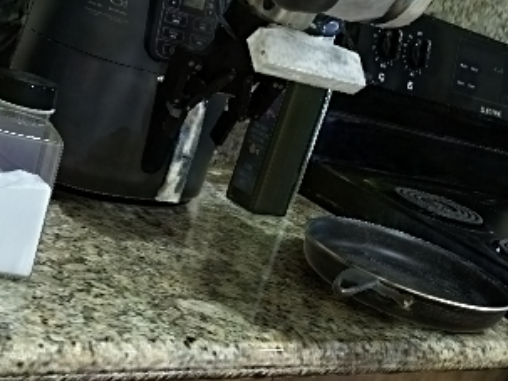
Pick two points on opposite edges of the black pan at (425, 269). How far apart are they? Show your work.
Physical size ≈ 24.6 cm
Edge pixels: (303, 238), (504, 314)
Size in pixels = √((504 − 303)² + (314 − 238)²) = 215 px
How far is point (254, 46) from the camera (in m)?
0.772
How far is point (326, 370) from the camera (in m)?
0.817
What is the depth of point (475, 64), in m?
1.515
